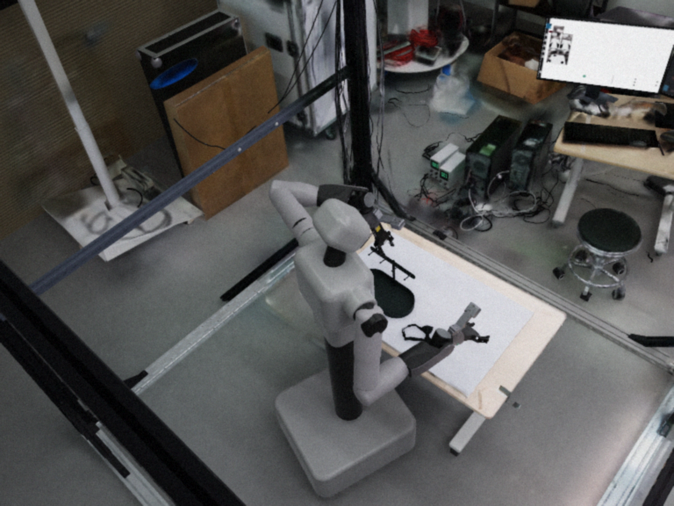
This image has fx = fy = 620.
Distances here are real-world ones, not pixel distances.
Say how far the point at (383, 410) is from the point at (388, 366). About 0.73 meters
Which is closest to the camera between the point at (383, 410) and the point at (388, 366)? The point at (388, 366)
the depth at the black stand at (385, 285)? About 2.73 meters
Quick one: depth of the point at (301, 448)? About 2.67 meters
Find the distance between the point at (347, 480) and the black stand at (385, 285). About 0.86 meters
